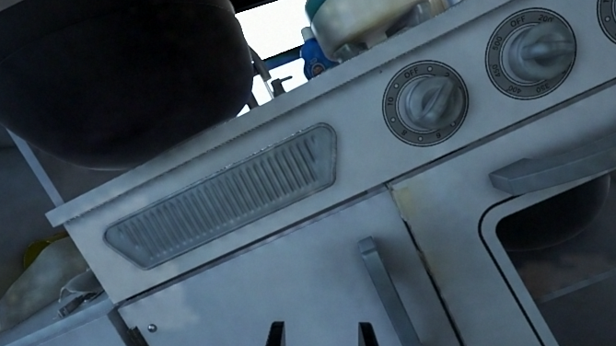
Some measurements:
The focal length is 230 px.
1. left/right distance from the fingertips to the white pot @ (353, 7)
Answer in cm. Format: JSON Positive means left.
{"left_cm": -3.0}
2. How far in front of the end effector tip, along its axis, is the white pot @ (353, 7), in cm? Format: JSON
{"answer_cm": 9.2}
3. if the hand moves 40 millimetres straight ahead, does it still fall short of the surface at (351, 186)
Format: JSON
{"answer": true}
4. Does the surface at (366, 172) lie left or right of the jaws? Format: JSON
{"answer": "right"}
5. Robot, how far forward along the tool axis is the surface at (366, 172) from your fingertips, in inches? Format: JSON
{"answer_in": 2.0}
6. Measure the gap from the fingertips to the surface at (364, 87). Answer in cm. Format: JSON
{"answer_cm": 14.7}
